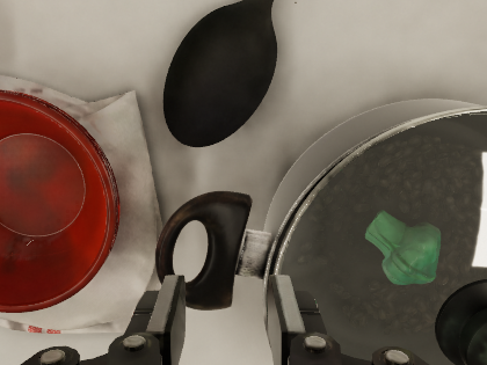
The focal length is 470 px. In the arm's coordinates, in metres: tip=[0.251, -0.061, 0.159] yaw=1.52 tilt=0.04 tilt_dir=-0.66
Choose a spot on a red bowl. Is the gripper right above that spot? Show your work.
Red bowl: pixel (29, 203)
Where the gripper would land: (235, 152)
Error right in the image ~ -0.165 m
Error up in the image ~ -0.040 m
Image right, in the arm's axes = (cos(yaw), sin(yaw)) = (cos(1.52), sin(1.52)) = (0.051, 0.999)
Image up, in the arm's axes = (-sin(yaw), cos(yaw)) = (-0.999, 0.051)
Move = error right * image right + error up * image up = -0.165 * (0.051, 0.999) + (-0.040) * (-0.999, 0.051) = (0.032, -0.167) m
New position = tip + move = (0.251, -0.061) + (0.032, -0.167) = (0.283, -0.228) m
Length of the move = sqrt(0.032**2 + (-0.167)**2) = 0.170 m
Lined up (within 0.02 m)? 0.170 >= 0.02, so no
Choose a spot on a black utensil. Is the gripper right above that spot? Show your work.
Black utensil: pixel (246, 50)
Where the gripper would land: (235, 152)
Error right in the image ~ 0.008 m
Error up in the image ~ 0.081 m
Image right, in the arm's axes = (cos(yaw), sin(yaw)) = (cos(1.52), sin(1.52)) = (0.051, 0.999)
Image up, in the arm's axes = (-sin(yaw), cos(yaw)) = (-0.999, 0.051)
Move = error right * image right + error up * image up = 0.008 * (0.051, 0.999) + 0.081 * (-0.999, 0.051) = (-0.081, 0.012) m
New position = tip + move = (0.251, -0.061) + (-0.081, 0.012) = (0.170, -0.049) m
Length of the move = sqrt((-0.081)**2 + 0.012**2) = 0.082 m
Lined up (within 0.02 m)? 0.082 >= 0.02, so no
